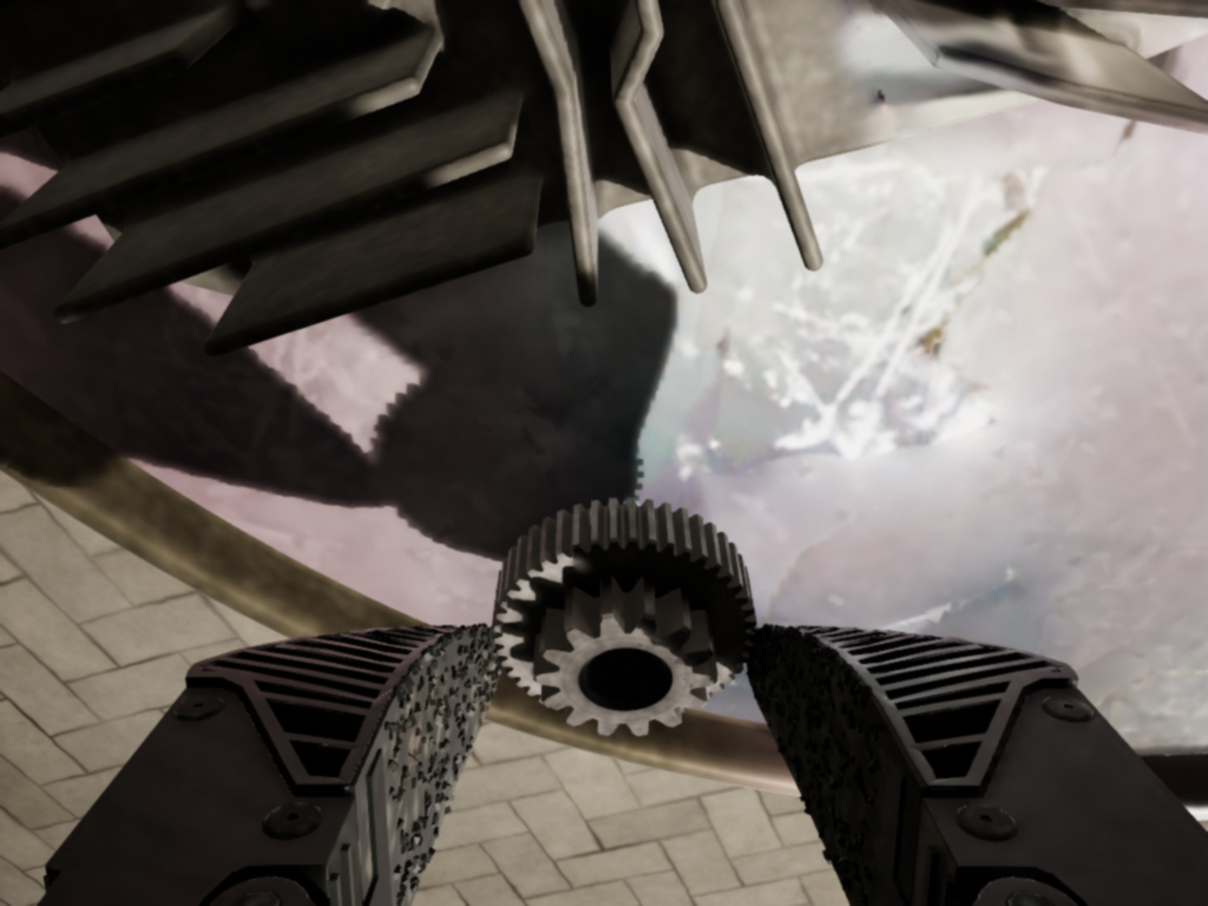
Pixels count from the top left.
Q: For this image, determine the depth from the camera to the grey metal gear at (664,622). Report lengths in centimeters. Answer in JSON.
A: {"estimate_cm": 15}
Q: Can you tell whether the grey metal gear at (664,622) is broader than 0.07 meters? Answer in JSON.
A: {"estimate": false}
